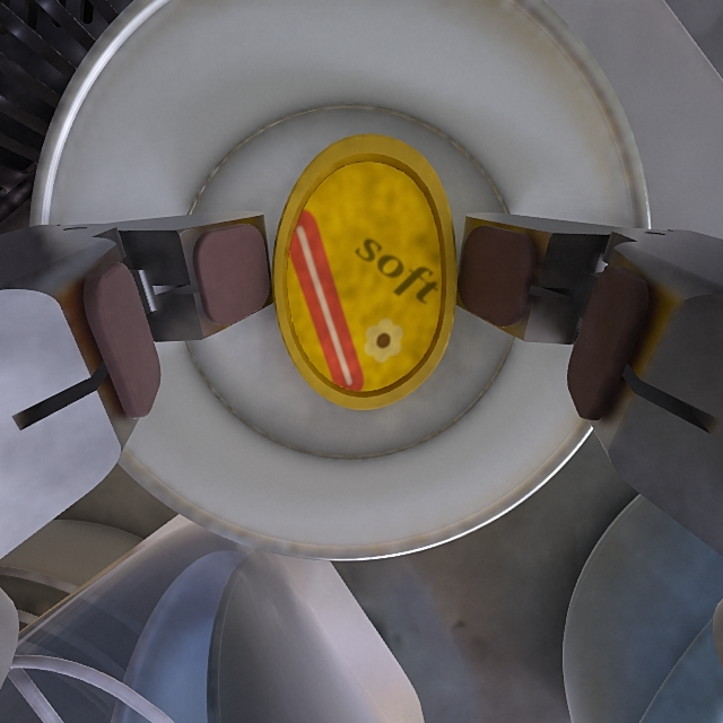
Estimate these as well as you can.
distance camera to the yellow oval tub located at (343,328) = 13.6 centimeters
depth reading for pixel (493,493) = 12.4 centimeters
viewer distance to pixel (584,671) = 15.5 centimeters
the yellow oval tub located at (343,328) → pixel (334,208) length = 4.3 centimeters
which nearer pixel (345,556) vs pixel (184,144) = pixel (345,556)
